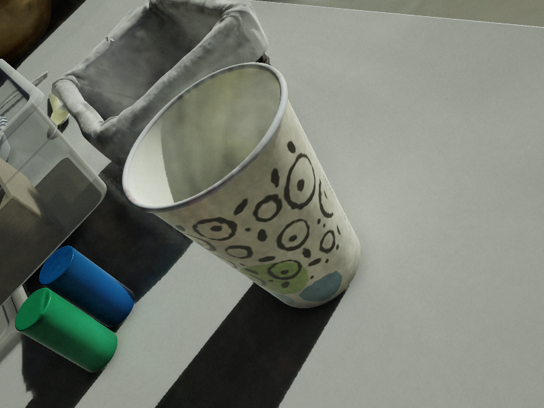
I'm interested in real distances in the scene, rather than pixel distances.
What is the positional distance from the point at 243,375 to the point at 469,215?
147mm

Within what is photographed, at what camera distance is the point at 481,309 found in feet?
0.785

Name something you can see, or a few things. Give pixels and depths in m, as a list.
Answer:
- patterned paper cup [252, 148]: 0.290 m
- green cylinder [76, 331]: 0.328 m
- blue cylinder [112, 307]: 0.357 m

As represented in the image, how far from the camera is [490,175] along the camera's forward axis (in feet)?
0.923

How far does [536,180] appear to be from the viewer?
0.265m

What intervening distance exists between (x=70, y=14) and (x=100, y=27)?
228 mm

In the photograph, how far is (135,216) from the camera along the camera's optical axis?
1.449ft

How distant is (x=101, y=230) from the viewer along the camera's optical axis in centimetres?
45.7

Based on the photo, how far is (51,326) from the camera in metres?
0.316

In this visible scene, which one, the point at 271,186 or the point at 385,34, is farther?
the point at 385,34

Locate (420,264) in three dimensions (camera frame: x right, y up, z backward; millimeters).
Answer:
(76, -31, -270)

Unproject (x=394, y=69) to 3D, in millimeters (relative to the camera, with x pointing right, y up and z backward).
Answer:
(89, 98, -381)

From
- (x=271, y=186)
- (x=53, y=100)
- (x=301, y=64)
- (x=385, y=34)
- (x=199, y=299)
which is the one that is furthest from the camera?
(x=53, y=100)

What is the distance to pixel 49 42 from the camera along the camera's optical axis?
0.977m

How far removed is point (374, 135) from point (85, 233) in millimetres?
272

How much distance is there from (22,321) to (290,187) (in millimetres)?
199

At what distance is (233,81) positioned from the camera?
0.859 ft

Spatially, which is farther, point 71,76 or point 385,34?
point 71,76
